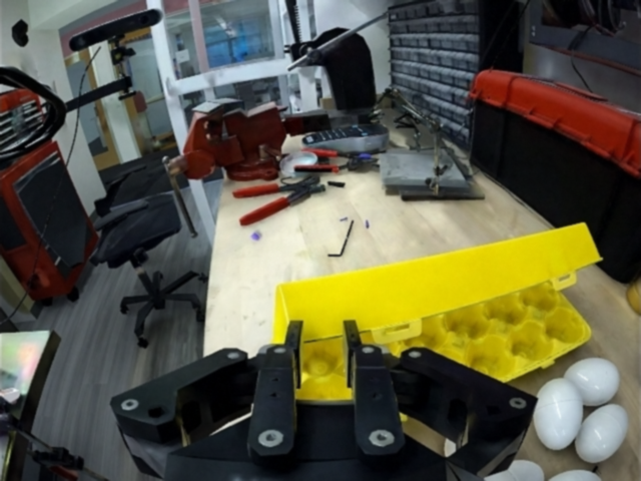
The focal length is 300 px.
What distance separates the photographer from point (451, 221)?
42.4 cm

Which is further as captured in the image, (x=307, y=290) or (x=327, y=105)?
(x=327, y=105)

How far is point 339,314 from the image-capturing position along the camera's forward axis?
6.72 inches

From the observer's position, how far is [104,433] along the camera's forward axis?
0.926 metres

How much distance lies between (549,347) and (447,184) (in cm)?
33.2

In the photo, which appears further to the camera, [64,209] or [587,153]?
[64,209]

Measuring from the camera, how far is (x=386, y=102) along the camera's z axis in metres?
1.037

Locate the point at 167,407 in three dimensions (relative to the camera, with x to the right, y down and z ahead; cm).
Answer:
(-4.5, 4.9, 7.1)

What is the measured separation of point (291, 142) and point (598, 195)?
0.709m

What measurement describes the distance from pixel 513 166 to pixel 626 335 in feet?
1.150

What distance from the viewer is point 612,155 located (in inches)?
9.45

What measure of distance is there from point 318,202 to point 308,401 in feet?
1.412

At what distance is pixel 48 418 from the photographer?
0.916m

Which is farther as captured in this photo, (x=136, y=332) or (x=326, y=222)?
(x=136, y=332)

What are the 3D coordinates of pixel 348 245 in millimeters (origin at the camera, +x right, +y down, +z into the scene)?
(37, 6, 402)

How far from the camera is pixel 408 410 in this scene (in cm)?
10.5

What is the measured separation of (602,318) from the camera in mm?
239
